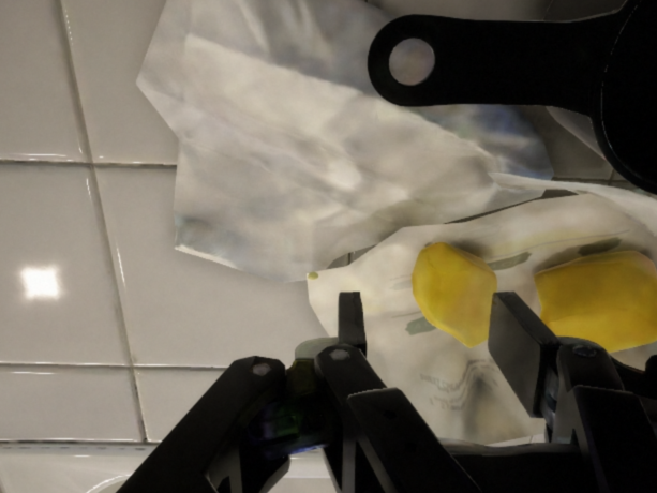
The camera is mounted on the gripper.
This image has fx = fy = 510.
Comparing the point at x=128, y=296 with the point at x=300, y=434, the nearer to the camera is the point at x=300, y=434.
Of the two, the point at x=374, y=465 and the yellow block at x=448, y=290, the farther is the yellow block at x=448, y=290.
The vector from the yellow block at x=448, y=290 to the point at x=374, y=465 has a length of 13.0 cm.
The extra depth of the point at x=393, y=130 over the point at x=544, y=38 is 5.9 cm.
The point at x=330, y=178 lies at roughly 21.5 cm from the camera.
